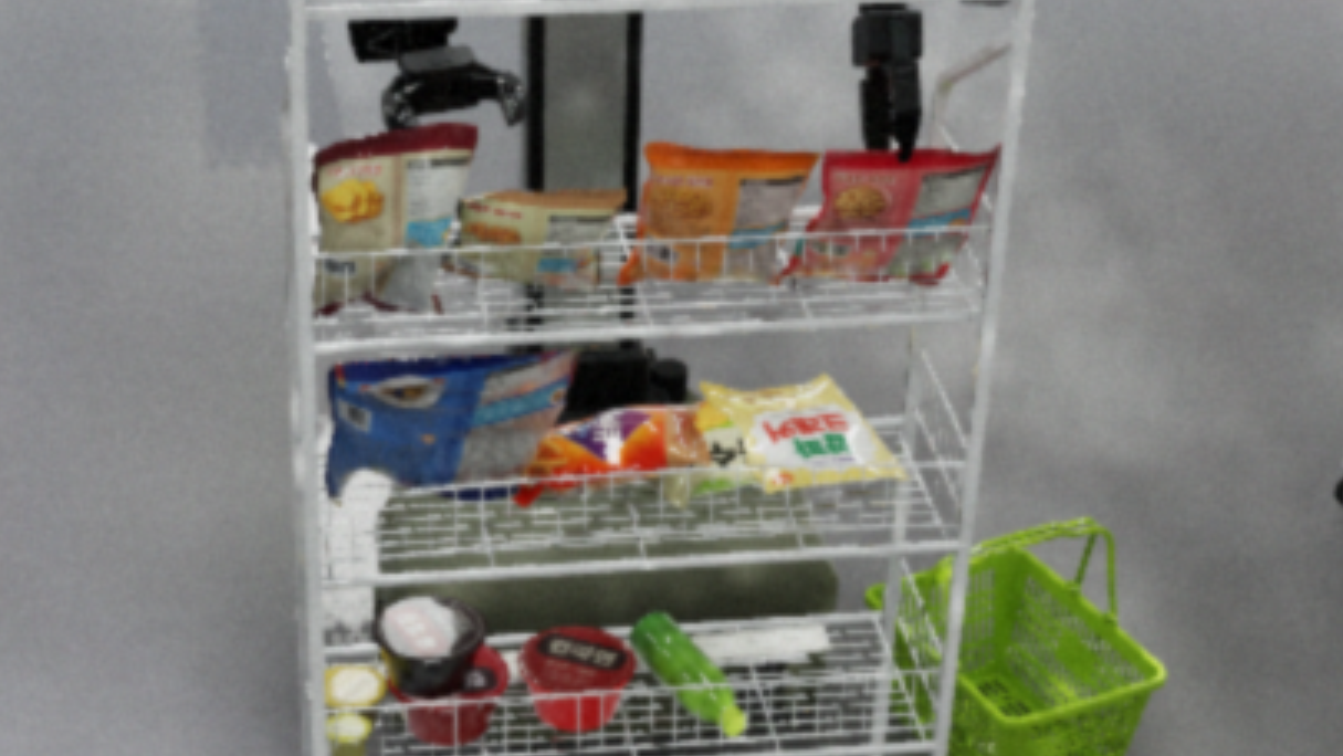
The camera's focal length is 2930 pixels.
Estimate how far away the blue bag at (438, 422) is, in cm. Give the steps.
True size ~ 23.1 cm
Edge pixels: (332, 429), (556, 416)
Size in the image = sqrt((556 - 332)**2 + (429 - 416)**2) = 224 px
Distance = focal length * true size / size in the image = 2930 * 23.1 / 224 = 302.2 cm
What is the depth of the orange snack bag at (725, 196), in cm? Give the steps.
True size ~ 15.2 cm
Edge pixels: (643, 191), (798, 201)
Size in the image = sqrt((798 - 643)**2 + (201 - 191)**2) = 155 px
Distance = focal length * true size / size in the image = 2930 * 15.2 / 155 = 287.3 cm
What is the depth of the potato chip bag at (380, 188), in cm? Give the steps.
True size ~ 14.5 cm
Edge pixels: (312, 191), (464, 185)
Size in the image = sqrt((464 - 312)**2 + (191 - 185)**2) = 152 px
Distance = focal length * true size / size in the image = 2930 * 14.5 / 152 = 279.5 cm
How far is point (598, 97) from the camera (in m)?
3.734
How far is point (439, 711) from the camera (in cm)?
317.2
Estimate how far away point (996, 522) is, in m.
4.340
